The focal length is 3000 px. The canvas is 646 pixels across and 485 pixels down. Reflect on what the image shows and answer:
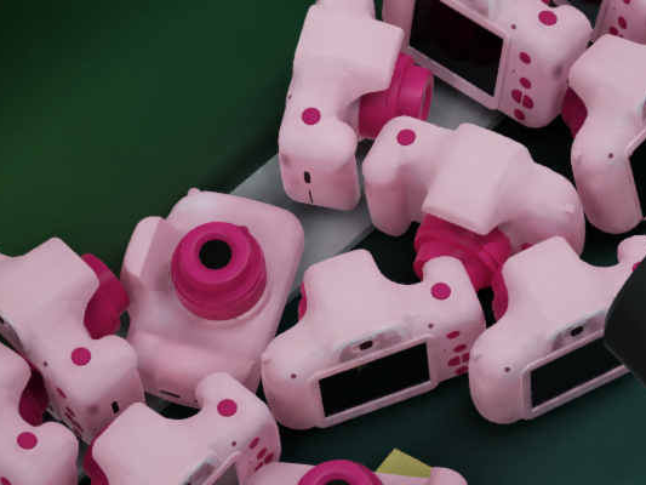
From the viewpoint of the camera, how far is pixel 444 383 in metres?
1.131

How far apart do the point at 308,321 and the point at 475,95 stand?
0.466ft

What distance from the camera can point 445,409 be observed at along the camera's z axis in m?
1.126

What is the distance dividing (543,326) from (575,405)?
0.200 feet

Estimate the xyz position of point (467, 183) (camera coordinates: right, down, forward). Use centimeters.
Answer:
(5.3, -2.2, 110.1)

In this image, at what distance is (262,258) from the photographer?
44.07 inches

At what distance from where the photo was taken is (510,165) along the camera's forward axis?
1104 millimetres

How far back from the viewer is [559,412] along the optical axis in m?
1.121

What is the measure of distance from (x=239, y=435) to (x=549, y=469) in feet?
0.399

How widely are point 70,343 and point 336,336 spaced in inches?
3.85

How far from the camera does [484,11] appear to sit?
1.148 m

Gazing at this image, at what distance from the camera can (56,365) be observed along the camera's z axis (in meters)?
1.088

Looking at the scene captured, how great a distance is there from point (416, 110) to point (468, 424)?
0.406ft

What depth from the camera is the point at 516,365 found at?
3.535 feet

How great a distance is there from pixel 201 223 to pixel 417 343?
0.108 metres

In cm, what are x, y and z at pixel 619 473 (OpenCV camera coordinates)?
(11.0, 8.5, 110.8)

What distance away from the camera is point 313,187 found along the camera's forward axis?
3.770 feet

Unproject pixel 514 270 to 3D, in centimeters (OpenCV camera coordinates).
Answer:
(6.9, 1.0, 108.5)
